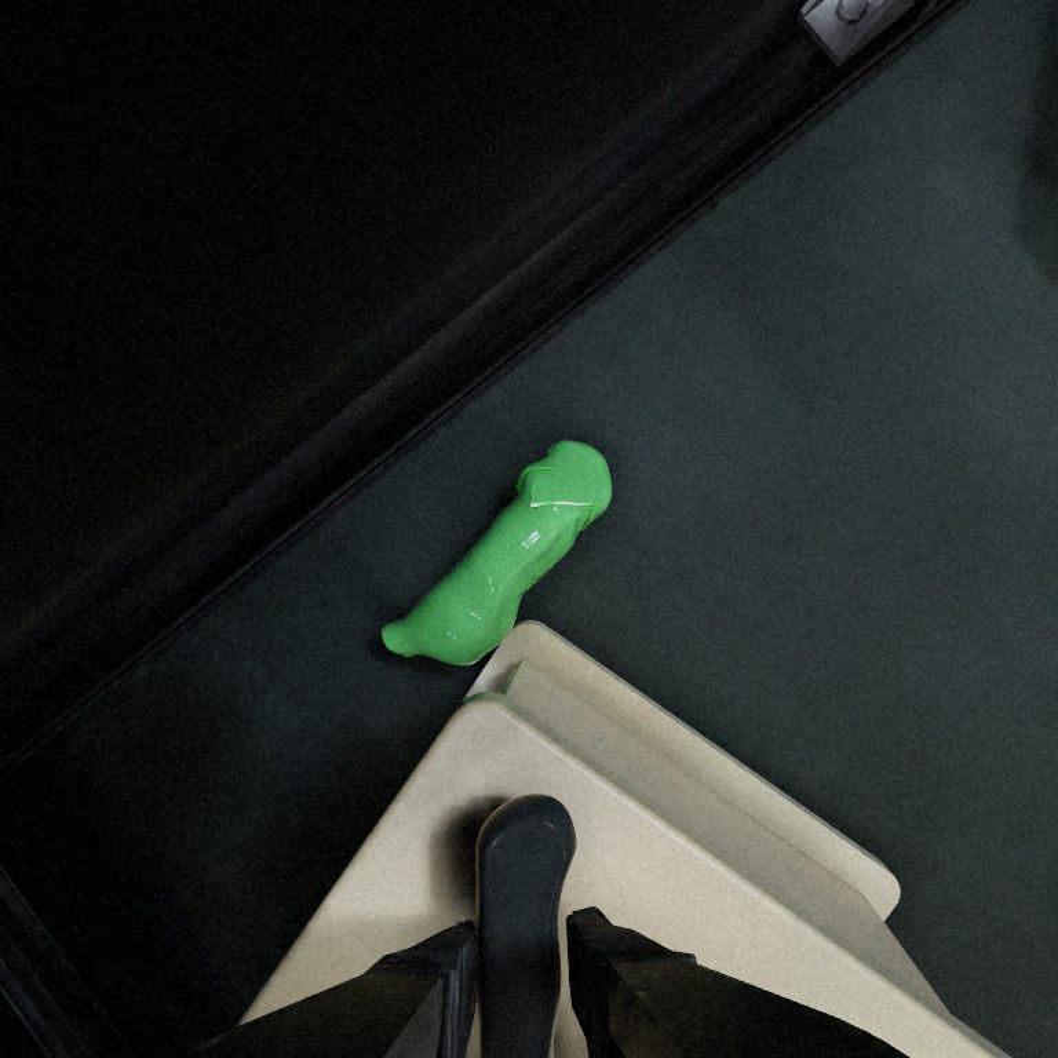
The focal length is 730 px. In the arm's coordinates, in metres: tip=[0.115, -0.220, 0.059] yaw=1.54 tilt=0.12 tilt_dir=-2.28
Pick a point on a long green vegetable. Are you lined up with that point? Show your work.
Long green vegetable: pixel (500, 554)
Where the gripper would land: (528, 897)
Gap right in the image ≈ -0.016 m
Gap up in the image ≈ 0.064 m
Image right, in the arm's axes = (cos(yaw), sin(yaw)) = (cos(1.54), sin(1.54)) = (0.031, 1.000)
Image up, in the arm's axes = (-sin(yaw), cos(yaw)) = (-1.000, 0.031)
Move = gap right * image right + gap up * image up = -0.016 * (0.031, 1.000) + 0.064 * (-1.000, 0.031) = (-0.064, -0.014) m
New position = tip + move = (0.115, -0.220) + (-0.064, -0.014) = (0.051, -0.234) m
Distance to move = sqrt((-0.064)^2 + (-0.014)^2) = 0.066 m
Lined up (within 0.02 m)? 0.066 >= 0.02, so no
